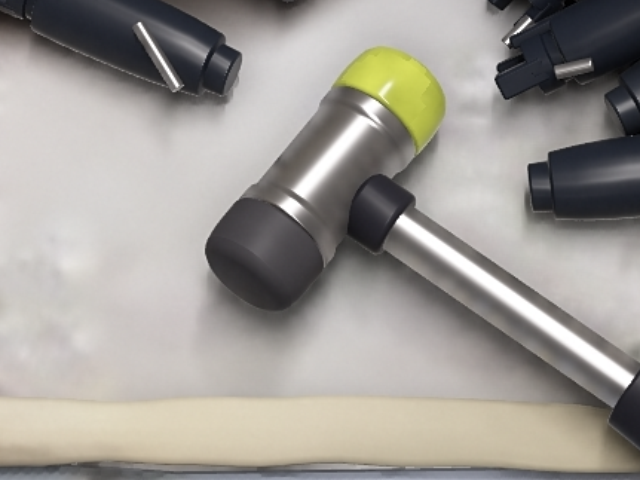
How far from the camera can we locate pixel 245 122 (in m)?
0.730

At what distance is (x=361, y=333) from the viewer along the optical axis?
2.348 feet

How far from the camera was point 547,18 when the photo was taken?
71.5 centimetres

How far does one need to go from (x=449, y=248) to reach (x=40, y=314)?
9.4cm

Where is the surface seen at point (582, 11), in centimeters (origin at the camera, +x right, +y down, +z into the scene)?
(5.7, -5.0, 70.9)

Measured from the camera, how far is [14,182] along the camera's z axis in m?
0.731

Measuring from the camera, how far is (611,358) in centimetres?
68.9

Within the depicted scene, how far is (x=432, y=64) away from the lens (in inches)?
28.77

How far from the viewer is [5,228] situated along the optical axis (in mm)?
728

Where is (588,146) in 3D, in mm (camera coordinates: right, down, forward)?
(59, -20, 709)

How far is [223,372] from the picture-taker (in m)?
0.716

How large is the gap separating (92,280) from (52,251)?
0.037ft

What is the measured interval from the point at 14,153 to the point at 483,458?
4.98 inches

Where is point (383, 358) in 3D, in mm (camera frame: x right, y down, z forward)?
(14, 26, 714)

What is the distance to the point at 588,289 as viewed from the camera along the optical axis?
71.4cm
